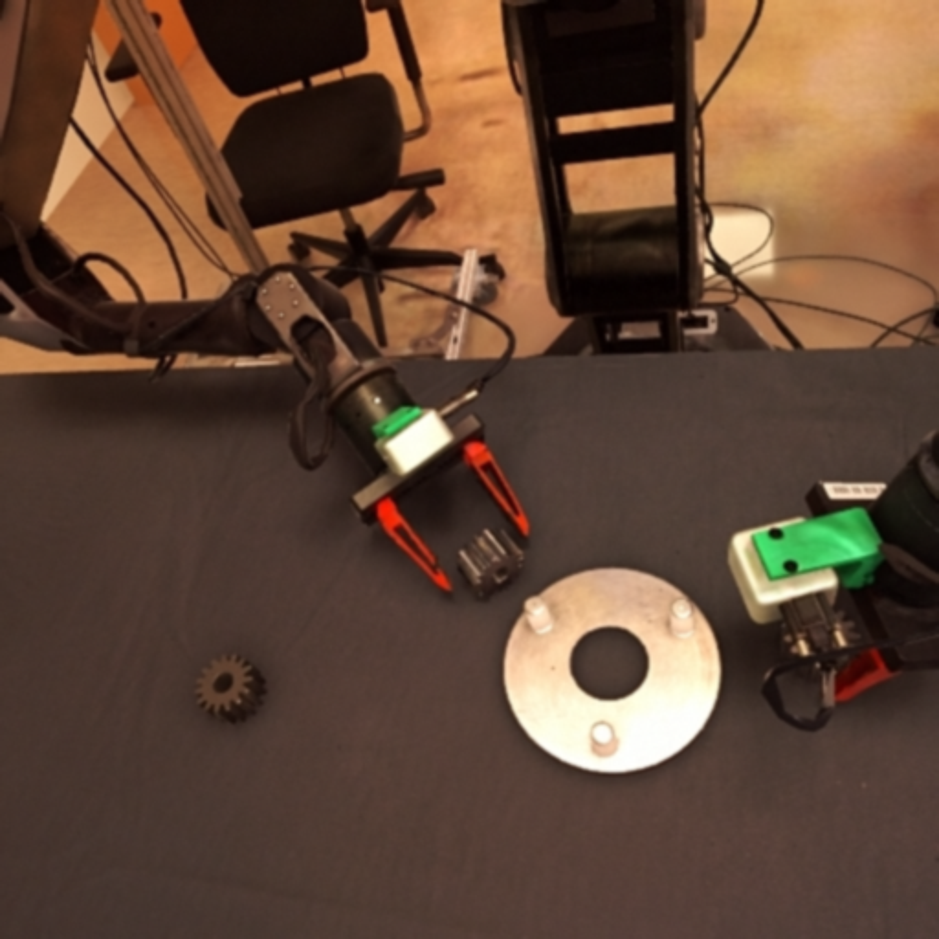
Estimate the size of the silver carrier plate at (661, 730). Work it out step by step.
Physical size ≈ 13.6 cm
Edge pixels: (504, 672), (720, 672)
Apparent size = 720 − 504 = 216 px
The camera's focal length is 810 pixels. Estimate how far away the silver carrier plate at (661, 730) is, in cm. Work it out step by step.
Depth = focal length × physical size ÷ apparent size = 810 × 13.6 ÷ 216 = 51.0 cm
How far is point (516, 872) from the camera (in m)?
0.471
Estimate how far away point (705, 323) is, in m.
1.442
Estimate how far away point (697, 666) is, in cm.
50.8
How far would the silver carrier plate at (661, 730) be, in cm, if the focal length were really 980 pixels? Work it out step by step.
Depth = focal length × physical size ÷ apparent size = 980 × 13.6 ÷ 216 = 61.7 cm
